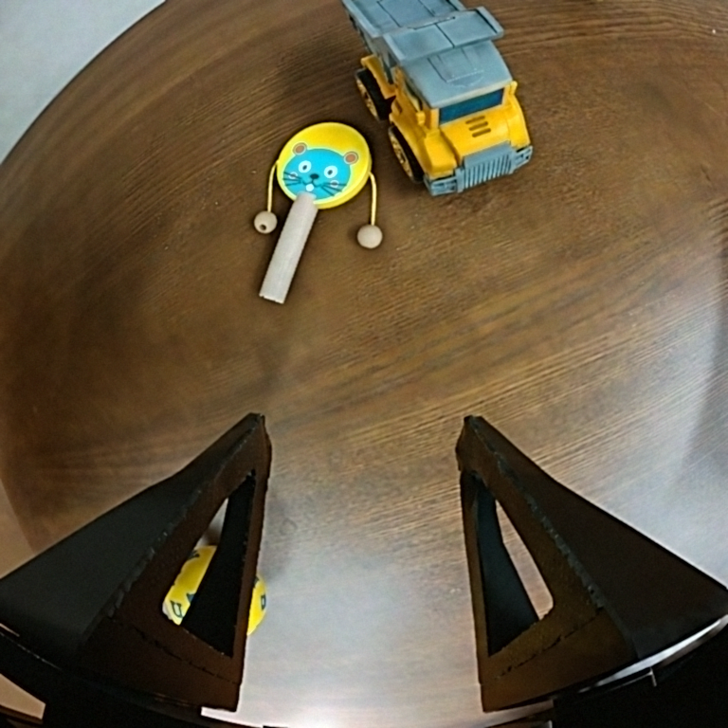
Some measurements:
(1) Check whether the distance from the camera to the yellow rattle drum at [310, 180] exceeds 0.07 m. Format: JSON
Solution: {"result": true}
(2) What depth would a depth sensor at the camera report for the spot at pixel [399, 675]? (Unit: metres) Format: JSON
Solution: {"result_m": 0.209}
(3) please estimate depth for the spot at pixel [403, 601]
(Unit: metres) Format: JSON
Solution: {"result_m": 0.201}
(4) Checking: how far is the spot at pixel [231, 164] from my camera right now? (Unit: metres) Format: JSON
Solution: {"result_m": 0.195}
